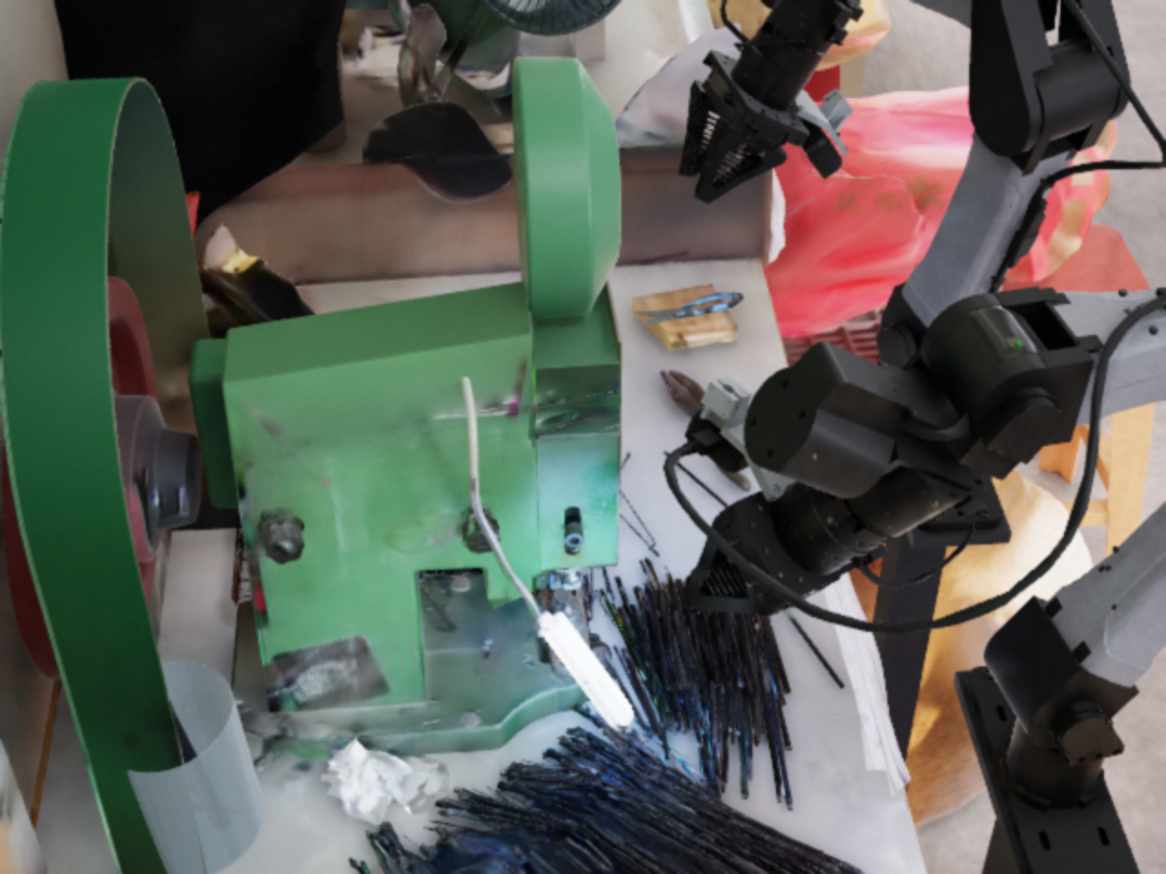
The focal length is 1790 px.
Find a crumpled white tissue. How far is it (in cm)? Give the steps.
Position in the image: (381, 778)
Endpoints: (375, 824), (392, 755)
Size in the image = sqrt((392 - 375)^2 + (824 - 755)^2) = 71 px
Actual size: about 5.2 cm
Depth = focal length * actual size / size in the image = 1790 * 5.2 / 71 = 131.1 cm
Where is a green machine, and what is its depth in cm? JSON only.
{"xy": [321, 481], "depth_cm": 111.9}
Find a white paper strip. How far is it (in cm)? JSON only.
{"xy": [862, 674], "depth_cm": 132.0}
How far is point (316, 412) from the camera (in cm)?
108.1
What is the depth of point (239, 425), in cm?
108.3
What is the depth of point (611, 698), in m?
1.114
